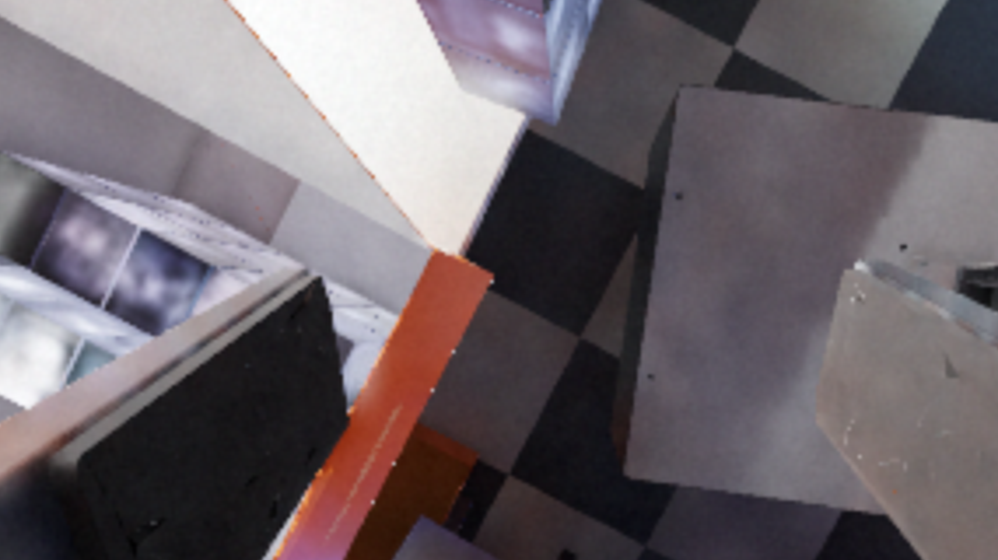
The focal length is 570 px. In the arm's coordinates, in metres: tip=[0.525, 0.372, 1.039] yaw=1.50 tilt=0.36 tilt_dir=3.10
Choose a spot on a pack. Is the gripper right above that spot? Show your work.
Pack: at (19, 204)
Going straight down, the gripper lands at: (571, 314)
Gap right in the image ~ -0.254 m
Gap up in the image ~ 0.057 m
Image right, in the arm's axes = (cos(yaw), sin(yaw)) = (cos(1.50), sin(1.50)) = (0.071, 0.997)
Image up, in the arm's axes = (-sin(yaw), cos(yaw)) = (-0.997, 0.071)
Move = gap right * image right + gap up * image up = -0.254 * (0.071, 0.997) + 0.057 * (-0.997, 0.071) = (-0.075, -0.249) m
Target = tip + move = (0.525, 0.372) + (-0.075, -0.249) = (0.450, 0.123) m
Length of the move = sqrt((-0.075)**2 + (-0.249)**2) = 0.260 m
Lined up (within 0.02 m)? 0.260 >= 0.02, so no
